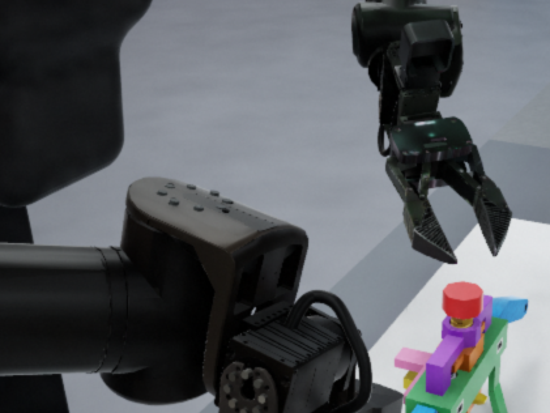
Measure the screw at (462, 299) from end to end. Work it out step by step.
True size ≈ 4.2 cm
Endpoints: (462, 281), (462, 328)
Size in pixels = 328 − 281 = 47 px
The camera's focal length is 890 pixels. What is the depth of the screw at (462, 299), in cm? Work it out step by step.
Distance = focal length × true size ÷ size in pixels = 890 × 4.2 ÷ 47 = 79.5 cm
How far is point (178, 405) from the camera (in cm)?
223.3
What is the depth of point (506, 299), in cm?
93.0
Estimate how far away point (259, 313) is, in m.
0.52
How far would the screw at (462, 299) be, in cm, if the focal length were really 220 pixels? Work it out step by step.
Distance = focal length × true size ÷ size in pixels = 220 × 4.2 ÷ 47 = 19.7 cm
